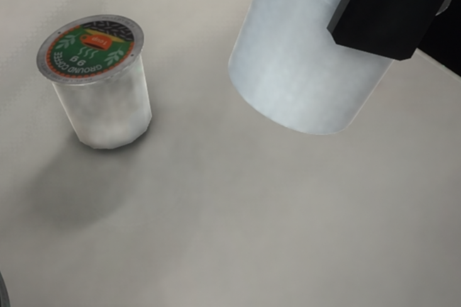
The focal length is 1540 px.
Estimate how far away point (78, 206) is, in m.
0.69
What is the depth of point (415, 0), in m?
0.36
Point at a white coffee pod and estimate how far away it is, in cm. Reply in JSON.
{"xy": [105, 71], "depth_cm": 68.2}
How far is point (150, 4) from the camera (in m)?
0.80
